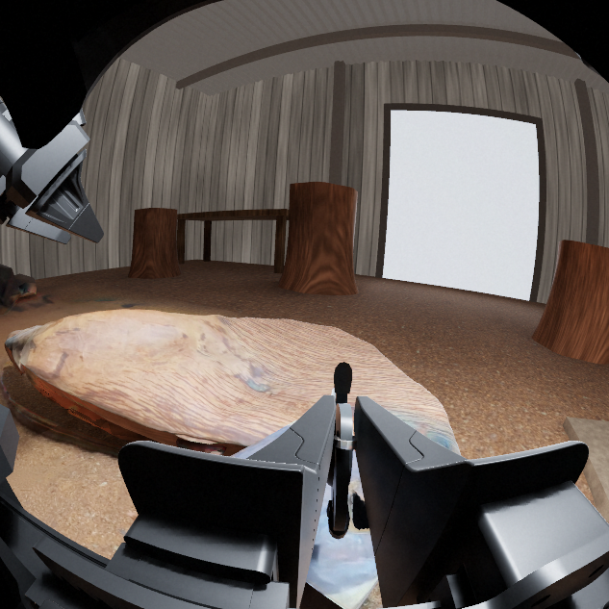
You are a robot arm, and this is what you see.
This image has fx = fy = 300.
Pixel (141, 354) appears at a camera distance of 41 cm.
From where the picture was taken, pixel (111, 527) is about 26 cm away.
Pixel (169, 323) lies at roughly 48 cm from the camera.
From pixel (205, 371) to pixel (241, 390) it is 6 cm.
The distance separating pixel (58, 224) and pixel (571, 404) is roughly 116 cm.
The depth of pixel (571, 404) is 61 cm.
